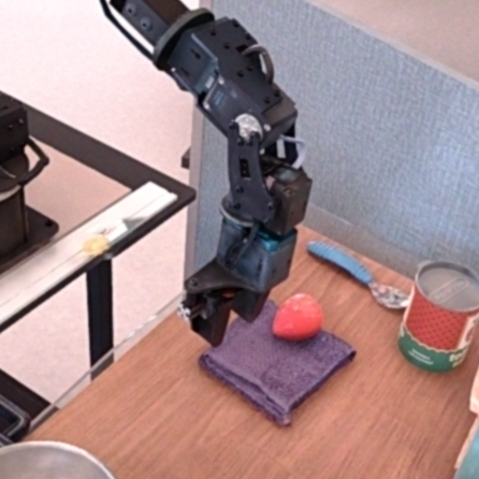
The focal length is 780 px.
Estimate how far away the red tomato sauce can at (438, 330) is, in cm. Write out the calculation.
Actual span ≈ 10.4 cm
Edge pixels: (427, 371), (458, 263)
Span in the image = √((458 − 427)² + (371 − 263)²) = 112 px
Distance from the camera = focal length × actual span ÷ span in the image = 780 × 10.4 ÷ 112 = 72.4 cm
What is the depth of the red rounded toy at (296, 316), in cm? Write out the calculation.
Actual span ≈ 4.3 cm
Edge pixels: (274, 316), (323, 316)
Span in the image = 323 − 274 = 49 px
Distance from the camera = focal length × actual span ÷ span in the image = 780 × 4.3 ÷ 49 = 68.4 cm
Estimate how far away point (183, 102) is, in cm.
243.0
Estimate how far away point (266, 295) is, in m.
0.59
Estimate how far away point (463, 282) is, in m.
0.71
